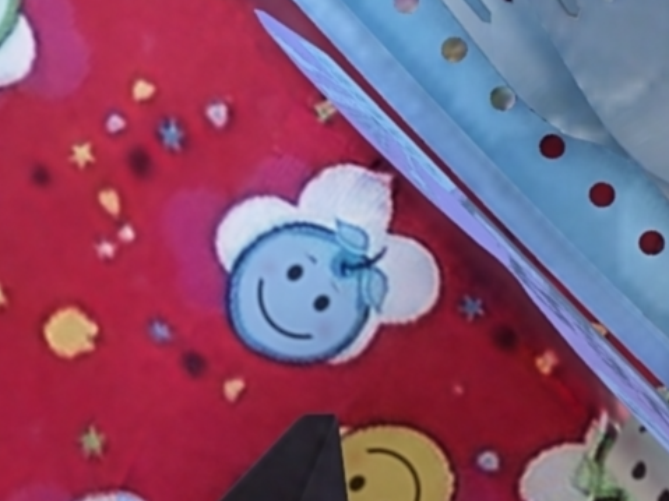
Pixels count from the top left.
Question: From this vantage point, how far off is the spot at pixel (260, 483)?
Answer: about 3.7 inches

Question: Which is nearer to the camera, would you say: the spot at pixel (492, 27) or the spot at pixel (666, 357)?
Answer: the spot at pixel (666, 357)

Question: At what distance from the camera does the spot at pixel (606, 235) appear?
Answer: about 10.1 inches

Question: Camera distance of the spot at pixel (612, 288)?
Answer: about 5.3 inches

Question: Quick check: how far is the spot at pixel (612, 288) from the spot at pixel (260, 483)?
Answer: about 2.1 inches

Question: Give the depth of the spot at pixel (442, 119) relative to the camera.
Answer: about 5.2 inches

